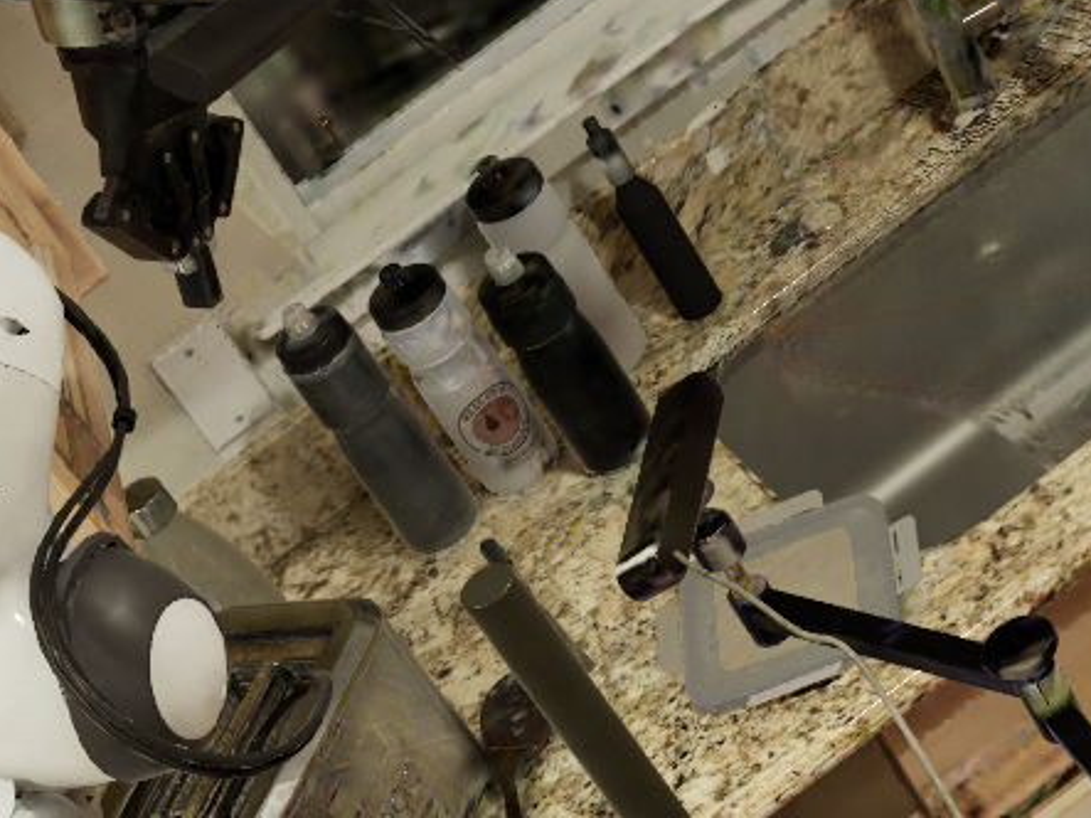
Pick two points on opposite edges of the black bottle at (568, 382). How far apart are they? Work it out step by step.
Physical size ≈ 7.3 cm
Edges: (539, 403), (612, 354)
Size in pixels = sqrt((612 - 539)^2 + (403 - 354)^2) = 88 px
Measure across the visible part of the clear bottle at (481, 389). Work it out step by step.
Physical size ≈ 7.2 cm
Edges: (438, 419), (509, 371)
Size in pixels = sqrt((509 - 438)^2 + (419 - 371)^2) = 86 px
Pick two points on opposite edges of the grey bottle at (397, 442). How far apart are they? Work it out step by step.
Physical size ≈ 7.0 cm
Edges: (354, 472), (423, 424)
Size in pixels = sqrt((423 - 354)^2 + (472 - 424)^2) = 84 px
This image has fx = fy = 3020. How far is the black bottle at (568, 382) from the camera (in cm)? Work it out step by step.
Depth = focal length * physical size / size in pixels = 3020 * 7.3 / 88 = 250.5 cm
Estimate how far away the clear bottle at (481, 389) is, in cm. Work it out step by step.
Depth = focal length * physical size / size in pixels = 3020 * 7.2 / 86 = 252.8 cm
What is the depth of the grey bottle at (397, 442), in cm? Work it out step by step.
Depth = focal length * physical size / size in pixels = 3020 * 7.0 / 84 = 251.7 cm
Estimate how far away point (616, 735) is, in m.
1.45
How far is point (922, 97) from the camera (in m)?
2.72
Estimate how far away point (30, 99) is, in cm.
245.5
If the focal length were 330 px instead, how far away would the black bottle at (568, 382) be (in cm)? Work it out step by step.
Depth = focal length * physical size / size in pixels = 330 * 7.3 / 88 = 27.4 cm
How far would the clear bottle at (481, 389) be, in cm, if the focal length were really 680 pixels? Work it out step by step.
Depth = focal length * physical size / size in pixels = 680 * 7.2 / 86 = 56.9 cm
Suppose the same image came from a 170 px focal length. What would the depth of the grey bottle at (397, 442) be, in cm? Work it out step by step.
Depth = focal length * physical size / size in pixels = 170 * 7.0 / 84 = 14.2 cm
